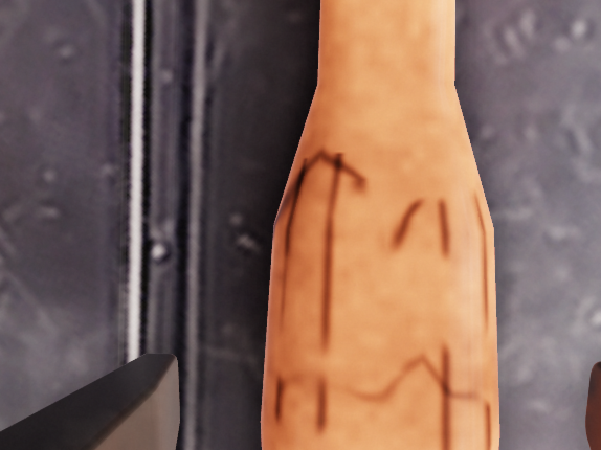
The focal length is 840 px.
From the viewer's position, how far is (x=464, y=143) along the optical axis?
0.10m

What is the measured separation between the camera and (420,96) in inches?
3.97

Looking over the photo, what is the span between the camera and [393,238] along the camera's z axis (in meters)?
0.10

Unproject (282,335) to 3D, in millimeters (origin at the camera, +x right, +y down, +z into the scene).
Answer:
(-2, 14, 104)

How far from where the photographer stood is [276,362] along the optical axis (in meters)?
0.10

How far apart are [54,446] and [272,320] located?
36 mm

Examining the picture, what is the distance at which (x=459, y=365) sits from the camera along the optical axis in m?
0.10

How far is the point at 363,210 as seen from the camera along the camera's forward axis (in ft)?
0.33

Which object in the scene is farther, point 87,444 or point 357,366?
point 357,366

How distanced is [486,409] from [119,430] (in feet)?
0.15

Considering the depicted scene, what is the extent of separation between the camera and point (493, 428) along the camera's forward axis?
0.10 m

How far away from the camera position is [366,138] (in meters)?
0.10

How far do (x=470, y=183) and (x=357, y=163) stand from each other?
0.046 ft

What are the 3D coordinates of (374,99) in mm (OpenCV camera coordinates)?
(9, -15, 101)

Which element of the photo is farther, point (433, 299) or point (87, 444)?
point (433, 299)

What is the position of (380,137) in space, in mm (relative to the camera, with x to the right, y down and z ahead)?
(10, -10, 101)

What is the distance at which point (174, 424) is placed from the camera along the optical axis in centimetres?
10.7

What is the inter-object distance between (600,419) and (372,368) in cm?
2.9

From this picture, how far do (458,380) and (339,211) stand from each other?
0.03 meters

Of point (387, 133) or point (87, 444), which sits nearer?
point (87, 444)
